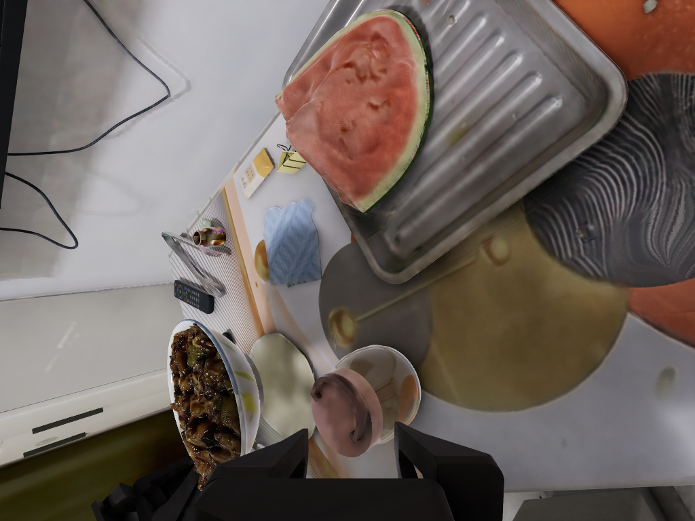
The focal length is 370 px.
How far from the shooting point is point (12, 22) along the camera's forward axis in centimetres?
36.6

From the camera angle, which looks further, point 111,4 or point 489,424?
point 111,4

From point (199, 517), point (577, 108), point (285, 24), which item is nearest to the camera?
point (199, 517)

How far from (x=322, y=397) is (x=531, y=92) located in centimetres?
38.3

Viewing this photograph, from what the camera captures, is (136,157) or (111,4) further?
(136,157)

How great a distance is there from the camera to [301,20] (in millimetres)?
630

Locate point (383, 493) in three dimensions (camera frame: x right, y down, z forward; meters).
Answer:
(0.010, 0.066, 0.104)

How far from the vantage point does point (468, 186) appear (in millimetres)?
395

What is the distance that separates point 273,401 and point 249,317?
158 mm

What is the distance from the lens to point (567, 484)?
1.150 ft

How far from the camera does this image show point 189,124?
734mm

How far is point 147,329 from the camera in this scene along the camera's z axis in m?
1.225

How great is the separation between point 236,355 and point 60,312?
1031mm

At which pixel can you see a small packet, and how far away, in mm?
(251,179), 637 mm

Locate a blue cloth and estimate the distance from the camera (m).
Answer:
[283, 244], 0.609 m

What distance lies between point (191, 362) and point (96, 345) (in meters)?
0.937

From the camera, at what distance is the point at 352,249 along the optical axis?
1.681ft

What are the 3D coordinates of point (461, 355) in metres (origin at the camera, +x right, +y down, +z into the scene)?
(0.128, 0.107, 0.414)

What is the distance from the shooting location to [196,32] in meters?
0.577
